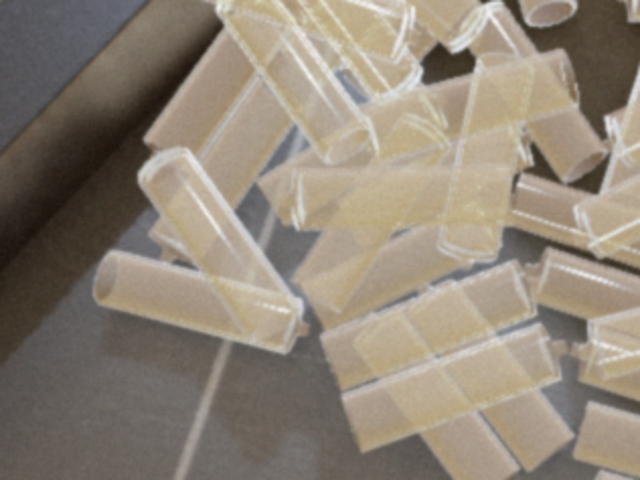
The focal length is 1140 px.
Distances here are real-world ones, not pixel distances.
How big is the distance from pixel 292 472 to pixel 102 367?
0.056 m

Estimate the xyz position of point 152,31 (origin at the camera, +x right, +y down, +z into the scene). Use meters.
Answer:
(-0.040, -0.051, 0.293)

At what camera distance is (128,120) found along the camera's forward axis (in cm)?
31.2

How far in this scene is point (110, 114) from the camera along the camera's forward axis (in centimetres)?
30.3

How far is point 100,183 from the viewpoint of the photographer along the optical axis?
31.5 centimetres

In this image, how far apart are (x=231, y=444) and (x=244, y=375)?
18 mm

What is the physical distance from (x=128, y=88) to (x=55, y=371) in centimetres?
7.4

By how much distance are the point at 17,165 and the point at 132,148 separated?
0.038 m

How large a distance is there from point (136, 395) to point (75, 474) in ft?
0.079

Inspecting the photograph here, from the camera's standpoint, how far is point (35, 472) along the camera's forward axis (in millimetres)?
295

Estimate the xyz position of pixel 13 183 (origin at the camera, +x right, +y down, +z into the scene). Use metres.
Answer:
(-0.072, -0.013, 0.290)

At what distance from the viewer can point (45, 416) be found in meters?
0.299

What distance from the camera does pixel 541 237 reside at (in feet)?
0.958

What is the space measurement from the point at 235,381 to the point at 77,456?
4.3cm

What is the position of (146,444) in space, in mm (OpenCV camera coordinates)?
(-43, 51, 292)

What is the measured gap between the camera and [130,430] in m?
0.294

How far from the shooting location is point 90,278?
307 mm

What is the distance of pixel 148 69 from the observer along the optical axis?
0.995 ft
